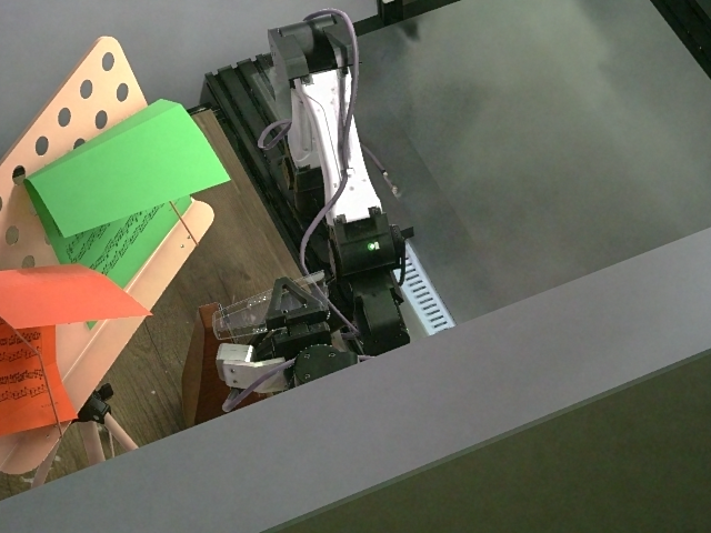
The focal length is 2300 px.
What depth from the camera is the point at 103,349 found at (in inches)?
95.54

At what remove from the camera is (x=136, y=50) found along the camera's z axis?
10.554 ft

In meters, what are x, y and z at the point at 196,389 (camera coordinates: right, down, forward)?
(-0.197, 0.152, 2.839)

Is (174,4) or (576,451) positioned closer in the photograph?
(576,451)

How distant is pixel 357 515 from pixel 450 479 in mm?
79

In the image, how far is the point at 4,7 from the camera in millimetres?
3061

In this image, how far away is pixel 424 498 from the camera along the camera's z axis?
5.863ft

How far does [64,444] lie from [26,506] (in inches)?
45.89

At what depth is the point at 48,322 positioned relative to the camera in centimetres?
217.4

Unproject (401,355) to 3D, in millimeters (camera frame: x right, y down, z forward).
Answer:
(36, 70, 1805)

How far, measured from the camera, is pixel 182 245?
2.508 meters

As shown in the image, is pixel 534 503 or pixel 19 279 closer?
pixel 534 503

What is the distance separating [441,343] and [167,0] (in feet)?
4.794

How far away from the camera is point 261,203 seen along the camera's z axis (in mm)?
3142

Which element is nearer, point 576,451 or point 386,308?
point 576,451

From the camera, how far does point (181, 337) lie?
9.851 ft

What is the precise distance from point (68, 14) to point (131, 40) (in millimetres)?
116
